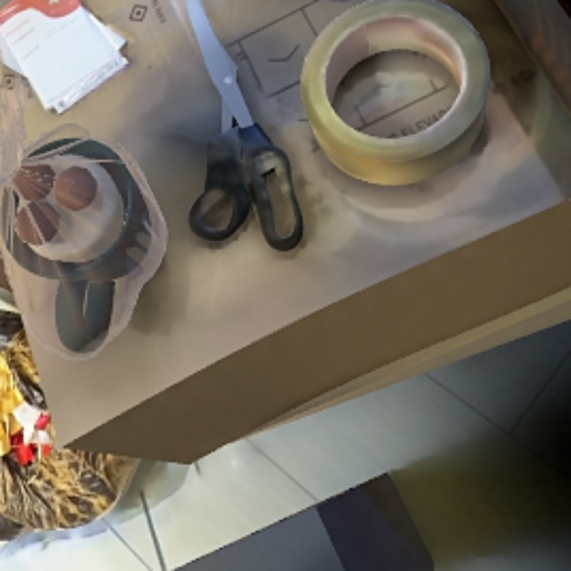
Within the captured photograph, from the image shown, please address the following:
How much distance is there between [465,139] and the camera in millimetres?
459

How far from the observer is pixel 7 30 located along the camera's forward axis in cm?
54.9

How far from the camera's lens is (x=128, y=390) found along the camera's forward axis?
0.492 m

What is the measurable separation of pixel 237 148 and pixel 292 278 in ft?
0.300

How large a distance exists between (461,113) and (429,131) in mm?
19

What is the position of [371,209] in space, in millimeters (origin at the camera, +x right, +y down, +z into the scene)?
(51, -48, 488)

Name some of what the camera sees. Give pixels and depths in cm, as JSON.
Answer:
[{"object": "scissors", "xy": [233, 158], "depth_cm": 49.9}]

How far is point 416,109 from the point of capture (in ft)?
1.629

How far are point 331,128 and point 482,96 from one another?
83 millimetres

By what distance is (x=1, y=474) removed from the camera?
1258mm

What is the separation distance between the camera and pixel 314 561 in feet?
1.502

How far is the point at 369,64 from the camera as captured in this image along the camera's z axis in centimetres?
50.7

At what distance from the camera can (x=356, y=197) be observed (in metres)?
0.491

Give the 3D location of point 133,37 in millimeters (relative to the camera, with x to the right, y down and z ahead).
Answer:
(-110, -180, 539)
